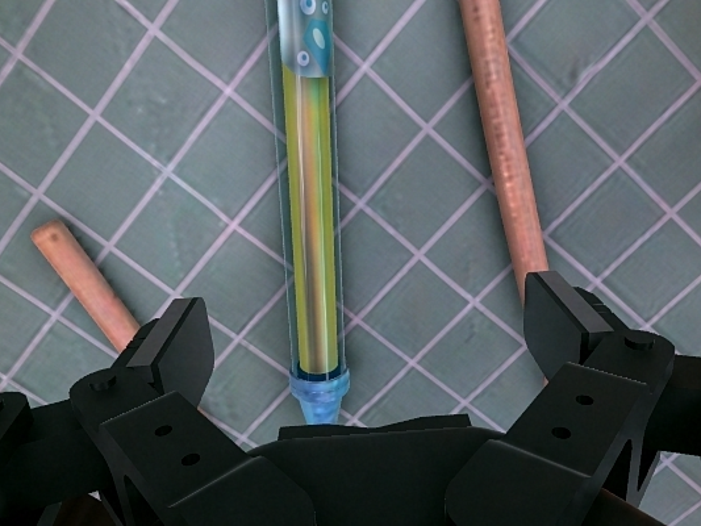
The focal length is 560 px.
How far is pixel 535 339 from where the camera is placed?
0.465 ft

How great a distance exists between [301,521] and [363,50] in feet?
0.707

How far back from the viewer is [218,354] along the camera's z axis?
11.41 inches

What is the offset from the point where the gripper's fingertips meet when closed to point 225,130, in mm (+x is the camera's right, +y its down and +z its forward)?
(-60, -72, 95)

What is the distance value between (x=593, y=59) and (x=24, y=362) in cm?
31.2

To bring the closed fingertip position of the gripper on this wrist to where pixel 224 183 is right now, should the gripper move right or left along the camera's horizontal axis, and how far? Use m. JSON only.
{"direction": "left", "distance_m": 0.063}

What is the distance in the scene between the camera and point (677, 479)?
0.320 metres

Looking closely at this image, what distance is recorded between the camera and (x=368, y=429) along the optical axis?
0.090 m

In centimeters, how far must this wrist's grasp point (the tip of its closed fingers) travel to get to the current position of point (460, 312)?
13.8

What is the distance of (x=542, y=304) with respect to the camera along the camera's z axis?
0.134 metres

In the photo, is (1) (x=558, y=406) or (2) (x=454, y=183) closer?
(1) (x=558, y=406)

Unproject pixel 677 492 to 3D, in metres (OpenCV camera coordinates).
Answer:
(0.191, 0.134, 0.323)

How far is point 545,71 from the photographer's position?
0.244m

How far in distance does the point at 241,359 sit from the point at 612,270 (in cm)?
19.3

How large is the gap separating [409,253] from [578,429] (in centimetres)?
19.9

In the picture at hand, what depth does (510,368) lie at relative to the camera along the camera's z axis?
11.58 inches

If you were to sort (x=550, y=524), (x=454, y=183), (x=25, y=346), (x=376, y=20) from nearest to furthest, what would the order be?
(x=550, y=524) < (x=376, y=20) < (x=454, y=183) < (x=25, y=346)

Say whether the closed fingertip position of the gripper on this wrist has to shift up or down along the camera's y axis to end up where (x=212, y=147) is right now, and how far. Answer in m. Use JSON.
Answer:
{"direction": "up", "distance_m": 0.065}

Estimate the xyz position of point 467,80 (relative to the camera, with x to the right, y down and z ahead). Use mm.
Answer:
(52, -80, 245)

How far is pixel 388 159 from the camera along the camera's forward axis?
25.6 centimetres

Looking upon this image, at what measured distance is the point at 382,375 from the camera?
294 mm

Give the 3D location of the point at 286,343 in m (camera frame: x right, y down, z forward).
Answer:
(-0.033, 0.042, 0.288)

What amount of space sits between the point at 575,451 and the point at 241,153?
21.3cm

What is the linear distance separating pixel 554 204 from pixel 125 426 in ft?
0.750

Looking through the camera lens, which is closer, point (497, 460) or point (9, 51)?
point (497, 460)

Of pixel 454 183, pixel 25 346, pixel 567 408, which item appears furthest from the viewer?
pixel 25 346

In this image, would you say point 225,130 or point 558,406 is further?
point 225,130
